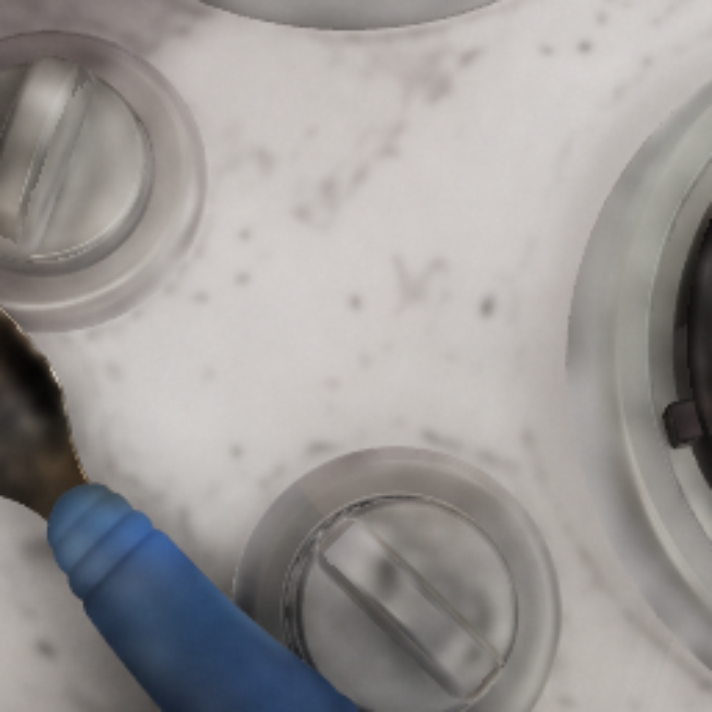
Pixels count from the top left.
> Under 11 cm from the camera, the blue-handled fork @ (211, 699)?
No.
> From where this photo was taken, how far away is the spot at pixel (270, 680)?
About 17.7 cm.
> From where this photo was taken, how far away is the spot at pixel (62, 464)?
About 19.3 cm.
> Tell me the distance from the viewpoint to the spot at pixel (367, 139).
About 21.8 cm.
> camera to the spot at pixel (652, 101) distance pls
About 22.2 cm.
